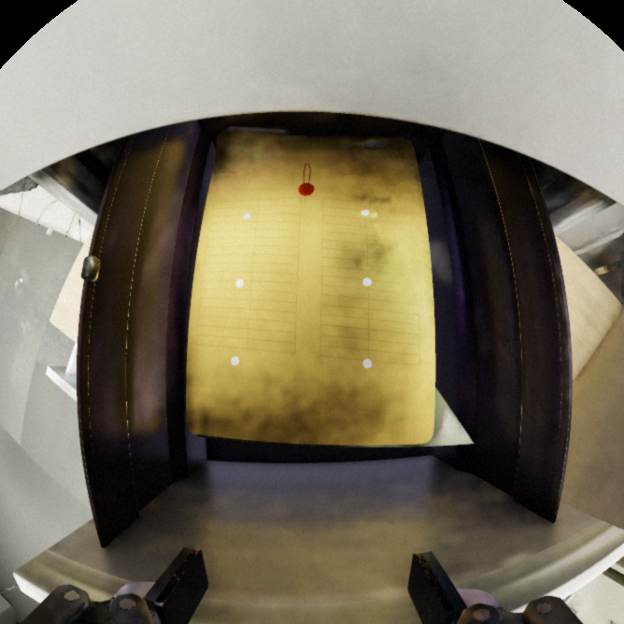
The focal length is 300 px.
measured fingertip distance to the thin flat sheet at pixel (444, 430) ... 196 millimeters.
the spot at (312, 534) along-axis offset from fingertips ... 78 millimeters.
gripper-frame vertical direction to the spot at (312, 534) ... Down.
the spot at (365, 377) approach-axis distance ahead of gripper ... 150 millimeters.
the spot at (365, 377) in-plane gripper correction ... 46 millimeters to the right; 76 millimeters up.
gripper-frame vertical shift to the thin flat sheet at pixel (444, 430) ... 25 millimeters up.
